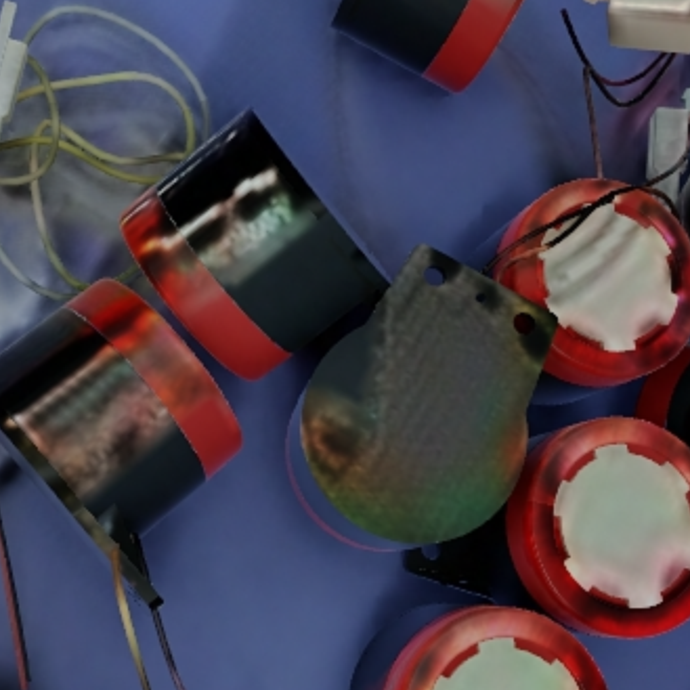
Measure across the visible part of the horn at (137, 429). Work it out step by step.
True size ≈ 4.5 cm
Edges: (50, 503), (207, 372)
Size in pixels = √((207 - 50)² + (503 - 372)²) = 204 px
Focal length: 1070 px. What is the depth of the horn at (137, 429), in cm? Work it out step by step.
Depth = focal length · true size / size in pixels = 1070 · 4.5 / 204 = 23.6 cm
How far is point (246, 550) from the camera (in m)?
0.276
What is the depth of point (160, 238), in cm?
23.7
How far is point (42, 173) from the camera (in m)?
0.279
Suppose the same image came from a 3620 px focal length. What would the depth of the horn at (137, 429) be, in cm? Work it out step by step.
Depth = focal length · true size / size in pixels = 3620 · 4.5 / 204 = 79.9 cm
